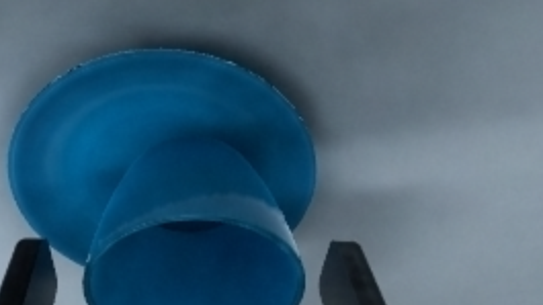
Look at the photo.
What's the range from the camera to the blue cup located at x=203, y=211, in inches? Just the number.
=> 4.0
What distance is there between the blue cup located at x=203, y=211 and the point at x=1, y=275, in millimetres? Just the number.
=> 125
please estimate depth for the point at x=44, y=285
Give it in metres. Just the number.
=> 0.109
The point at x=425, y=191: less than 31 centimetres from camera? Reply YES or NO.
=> YES
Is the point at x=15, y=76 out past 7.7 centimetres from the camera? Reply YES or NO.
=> YES
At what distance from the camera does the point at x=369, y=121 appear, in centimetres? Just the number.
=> 15.4
